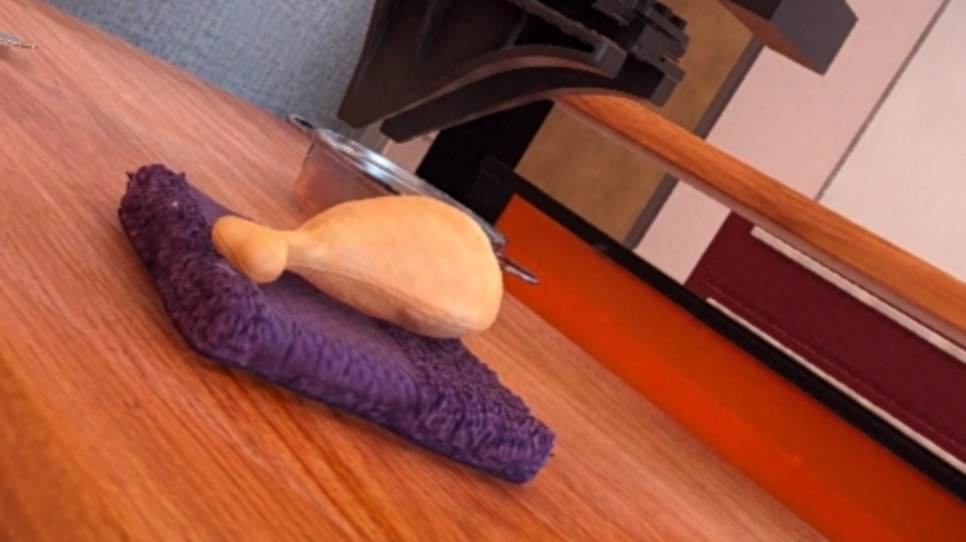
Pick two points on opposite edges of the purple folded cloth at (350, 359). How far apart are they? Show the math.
Actual size ≈ 12.9 cm
Endpoints: (120, 220), (538, 473)
Size in pixels = √((538 - 120)² + (473 - 220)²) = 489 px
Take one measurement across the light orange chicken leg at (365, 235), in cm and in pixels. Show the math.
Actual size ≈ 2.9 cm
Endpoints: (345, 303), (377, 198)
Size in pixels = √((377 - 345)² + (303 - 198)²) = 110 px
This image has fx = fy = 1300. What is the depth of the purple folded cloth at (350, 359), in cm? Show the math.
Distance from the camera = focal length · actual size / size in pixels = 1300 · 12.9 / 489 = 34.3 cm
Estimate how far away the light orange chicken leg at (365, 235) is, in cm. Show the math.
Distance from the camera = focal length · actual size / size in pixels = 1300 · 2.9 / 110 = 34.3 cm
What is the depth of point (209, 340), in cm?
28.8
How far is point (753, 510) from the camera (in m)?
0.499
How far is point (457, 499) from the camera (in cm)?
30.4
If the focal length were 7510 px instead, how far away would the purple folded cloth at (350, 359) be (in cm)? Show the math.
Distance from the camera = focal length · actual size / size in pixels = 7510 · 12.9 / 489 = 198.1 cm
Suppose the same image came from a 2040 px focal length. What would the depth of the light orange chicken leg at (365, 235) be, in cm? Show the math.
Distance from the camera = focal length · actual size / size in pixels = 2040 · 2.9 / 110 = 53.8 cm
